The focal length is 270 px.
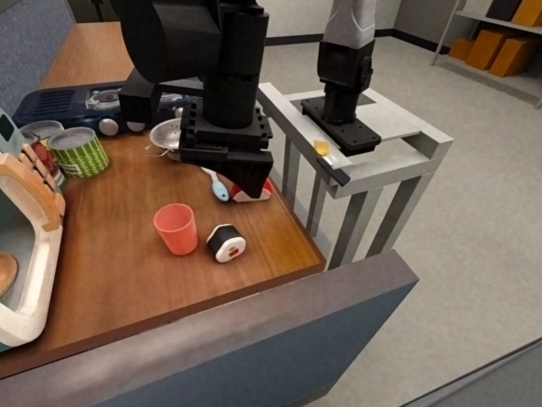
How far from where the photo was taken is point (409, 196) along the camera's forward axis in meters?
0.615

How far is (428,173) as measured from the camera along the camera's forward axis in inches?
22.58

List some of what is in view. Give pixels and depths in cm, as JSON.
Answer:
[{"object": "silver metal colander", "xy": [173, 140], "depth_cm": 47.9}, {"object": "white slotted spatula", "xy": [222, 195], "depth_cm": 37.7}]

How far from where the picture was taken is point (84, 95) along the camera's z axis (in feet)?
1.718

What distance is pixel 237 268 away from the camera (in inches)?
12.17

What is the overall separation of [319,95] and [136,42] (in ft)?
2.097

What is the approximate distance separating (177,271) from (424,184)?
552mm

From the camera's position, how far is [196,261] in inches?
12.37

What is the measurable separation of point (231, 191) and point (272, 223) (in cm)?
7.7

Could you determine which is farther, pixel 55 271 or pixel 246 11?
pixel 55 271

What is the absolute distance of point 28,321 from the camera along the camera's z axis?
0.233m

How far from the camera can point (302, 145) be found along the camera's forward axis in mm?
531

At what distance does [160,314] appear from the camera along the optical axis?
0.883 feet

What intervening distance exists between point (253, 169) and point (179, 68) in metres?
0.149

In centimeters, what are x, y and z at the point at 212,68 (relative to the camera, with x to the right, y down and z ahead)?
(-4.8, -11.1, 21.9)

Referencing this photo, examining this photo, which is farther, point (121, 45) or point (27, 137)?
point (121, 45)

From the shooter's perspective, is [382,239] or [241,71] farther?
[382,239]

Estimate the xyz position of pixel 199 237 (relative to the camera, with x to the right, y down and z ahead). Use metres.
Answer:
(-0.091, 0.044, 0.339)
